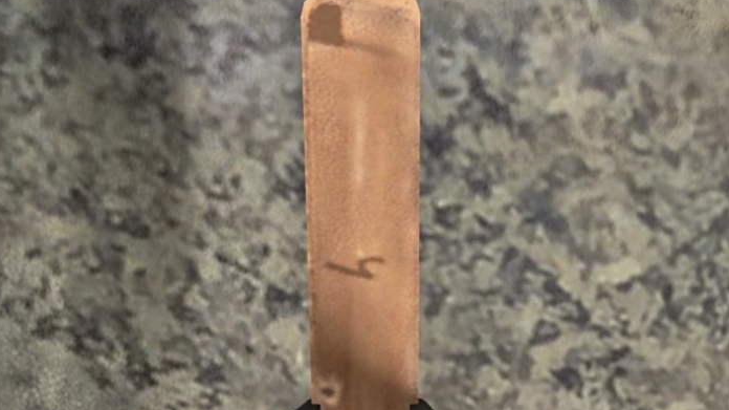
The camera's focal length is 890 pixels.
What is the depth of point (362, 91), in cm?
15.7
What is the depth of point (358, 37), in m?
0.154
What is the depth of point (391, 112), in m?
0.158
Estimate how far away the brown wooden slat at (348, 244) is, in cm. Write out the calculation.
Real size ≈ 2.1 cm
Opposite edges: (307, 244), (418, 244)
Size in the image = 418 − 307 = 111 px
Depth = focal length × real size / size in the image = 890 × 2.1 / 111 = 16.8 cm
